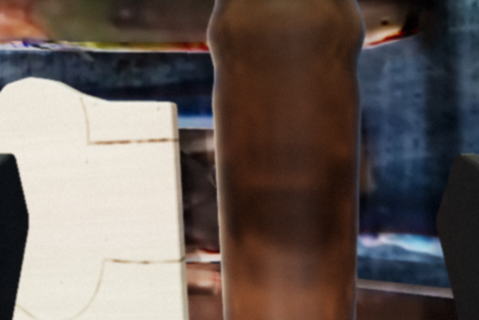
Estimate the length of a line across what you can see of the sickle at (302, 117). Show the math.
Actual size ≈ 3.0 cm
Endpoints: (213, 119), (361, 117)
Size in the image = √((361 - 213)² + (119 - 117)²) = 148 px
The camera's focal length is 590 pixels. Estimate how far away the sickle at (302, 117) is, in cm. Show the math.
Distance from the camera = focal length · actual size / size in the image = 590 · 3.0 / 148 = 12.0 cm
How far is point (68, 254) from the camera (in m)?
0.318
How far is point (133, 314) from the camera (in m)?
0.308
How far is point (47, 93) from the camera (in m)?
0.325
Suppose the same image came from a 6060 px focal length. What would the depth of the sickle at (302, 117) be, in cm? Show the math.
Distance from the camera = focal length · actual size / size in the image = 6060 · 3.0 / 148 = 122.8 cm
